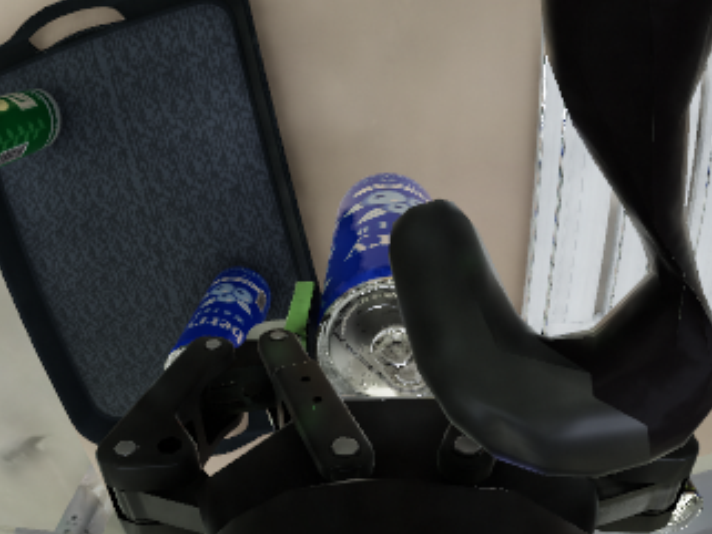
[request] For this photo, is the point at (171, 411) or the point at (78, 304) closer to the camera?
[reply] point at (171, 411)
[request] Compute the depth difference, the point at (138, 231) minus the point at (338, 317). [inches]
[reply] 11.0
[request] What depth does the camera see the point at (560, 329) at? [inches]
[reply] 18.8
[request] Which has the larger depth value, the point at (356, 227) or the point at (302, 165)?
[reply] point at (302, 165)
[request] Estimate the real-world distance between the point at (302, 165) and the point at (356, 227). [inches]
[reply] 9.0
